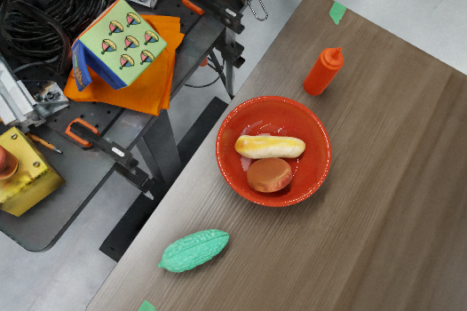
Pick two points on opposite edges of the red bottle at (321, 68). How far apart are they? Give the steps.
Real size ≈ 3.5 cm
Edge pixels: (314, 63), (333, 77)
Size in pixels = √((333 − 314)² + (77 − 63)²) = 24 px
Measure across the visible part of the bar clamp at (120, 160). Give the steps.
Real size ≈ 15.9 cm
Edge pixels: (71, 122), (152, 185)
Size in pixels = √((152 − 71)² + (185 − 122)²) = 103 px
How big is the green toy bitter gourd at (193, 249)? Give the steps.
Real size ≈ 9.8 cm
Edge pixels: (158, 266), (228, 234)
Size in pixels = √((228 − 158)² + (266 − 234)²) = 77 px
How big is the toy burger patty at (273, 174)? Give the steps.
Real size ≈ 6.3 cm
Edge pixels: (246, 174), (292, 174)
Size in pixels = 292 − 246 = 46 px
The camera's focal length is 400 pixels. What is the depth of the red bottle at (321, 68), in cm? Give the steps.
Depth = focal length × real size / size in pixels = 400 × 3.5 / 24 = 58.3 cm
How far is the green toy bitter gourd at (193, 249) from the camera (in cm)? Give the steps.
Depth = focal length × real size / size in pixels = 400 × 9.8 / 77 = 50.9 cm
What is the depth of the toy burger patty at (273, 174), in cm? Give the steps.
Depth = focal length × real size / size in pixels = 400 × 6.3 / 46 = 54.8 cm
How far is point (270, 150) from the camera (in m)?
0.572
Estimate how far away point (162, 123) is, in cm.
86.2
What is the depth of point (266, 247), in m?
0.559
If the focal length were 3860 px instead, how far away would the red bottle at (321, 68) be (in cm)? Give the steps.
Depth = focal length × real size / size in pixels = 3860 × 3.5 / 24 = 562.9 cm
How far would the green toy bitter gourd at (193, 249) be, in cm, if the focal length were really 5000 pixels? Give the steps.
Depth = focal length × real size / size in pixels = 5000 × 9.8 / 77 = 636.4 cm
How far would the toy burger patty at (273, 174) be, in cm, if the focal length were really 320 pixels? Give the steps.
Depth = focal length × real size / size in pixels = 320 × 6.3 / 46 = 43.8 cm
